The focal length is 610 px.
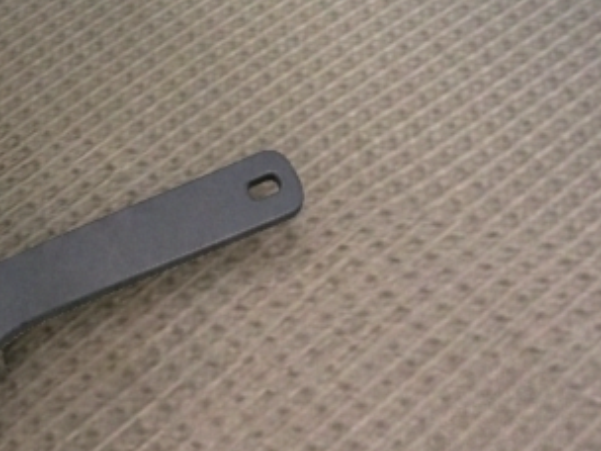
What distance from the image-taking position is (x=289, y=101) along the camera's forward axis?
26.9 cm

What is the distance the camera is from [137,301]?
22.1cm

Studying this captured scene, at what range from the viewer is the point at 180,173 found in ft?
0.817

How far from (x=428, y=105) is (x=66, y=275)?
0.166m

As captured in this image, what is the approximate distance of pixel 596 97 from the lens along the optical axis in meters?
0.280

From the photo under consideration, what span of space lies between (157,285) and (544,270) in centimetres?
14.4

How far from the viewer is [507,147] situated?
0.873ft

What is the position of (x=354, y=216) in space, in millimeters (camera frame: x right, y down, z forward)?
(20, -2, 246)

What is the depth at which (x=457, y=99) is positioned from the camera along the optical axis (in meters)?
0.275

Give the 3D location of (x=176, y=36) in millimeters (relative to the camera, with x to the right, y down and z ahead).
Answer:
(-57, -84, 282)

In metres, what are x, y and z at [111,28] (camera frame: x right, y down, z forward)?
(-0.088, -0.089, 0.282)

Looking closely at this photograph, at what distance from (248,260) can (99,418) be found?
0.081m

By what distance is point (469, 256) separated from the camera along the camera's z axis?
0.242 m

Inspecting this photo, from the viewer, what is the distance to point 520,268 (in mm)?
241

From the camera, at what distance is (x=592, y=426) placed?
21.6cm
